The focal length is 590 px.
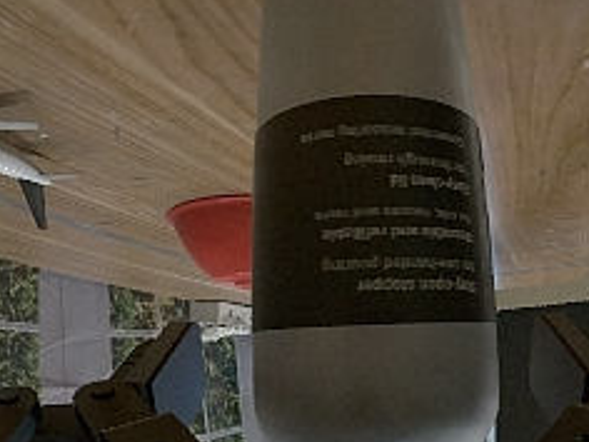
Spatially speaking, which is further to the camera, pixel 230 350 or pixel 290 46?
pixel 230 350

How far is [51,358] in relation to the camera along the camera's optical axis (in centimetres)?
79.9

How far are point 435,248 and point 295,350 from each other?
0.036 meters

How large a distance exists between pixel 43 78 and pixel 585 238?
574mm

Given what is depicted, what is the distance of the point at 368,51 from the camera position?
0.132 m

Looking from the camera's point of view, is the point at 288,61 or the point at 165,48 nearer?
the point at 288,61

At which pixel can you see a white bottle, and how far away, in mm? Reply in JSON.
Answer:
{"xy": [360, 126], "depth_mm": 127}

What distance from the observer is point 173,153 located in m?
0.349

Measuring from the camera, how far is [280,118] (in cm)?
13.8

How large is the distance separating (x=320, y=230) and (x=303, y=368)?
2.9 centimetres

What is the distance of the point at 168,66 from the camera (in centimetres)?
24.4

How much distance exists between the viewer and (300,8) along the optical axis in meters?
0.142

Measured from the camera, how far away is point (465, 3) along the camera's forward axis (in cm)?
19.5

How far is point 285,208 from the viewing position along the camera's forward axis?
132 millimetres

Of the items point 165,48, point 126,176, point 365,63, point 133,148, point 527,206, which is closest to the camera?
point 365,63

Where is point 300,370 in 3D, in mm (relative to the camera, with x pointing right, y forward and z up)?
(1, 121, -31)

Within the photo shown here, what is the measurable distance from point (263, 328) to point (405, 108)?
59 millimetres

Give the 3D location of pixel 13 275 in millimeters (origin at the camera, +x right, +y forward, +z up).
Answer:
(-393, 763, -82)
